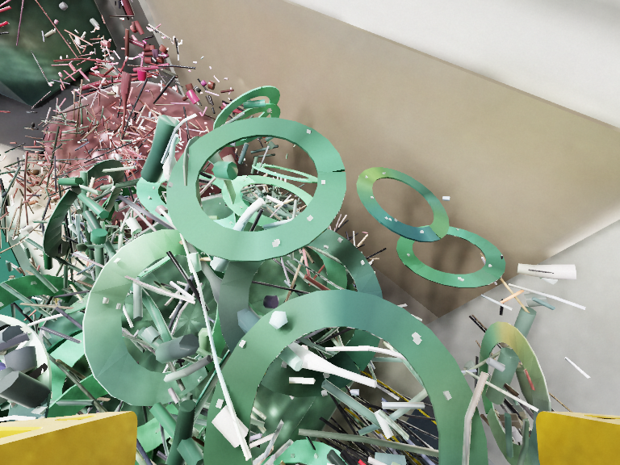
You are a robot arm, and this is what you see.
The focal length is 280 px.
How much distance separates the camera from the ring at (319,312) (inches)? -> 3.2 inches
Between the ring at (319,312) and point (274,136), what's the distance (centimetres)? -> 7.4 centimetres
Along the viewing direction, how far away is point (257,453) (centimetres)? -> 12.6 centimetres
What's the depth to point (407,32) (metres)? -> 0.164 metres
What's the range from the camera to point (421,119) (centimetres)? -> 19.0 centimetres
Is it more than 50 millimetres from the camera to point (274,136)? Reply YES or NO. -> YES
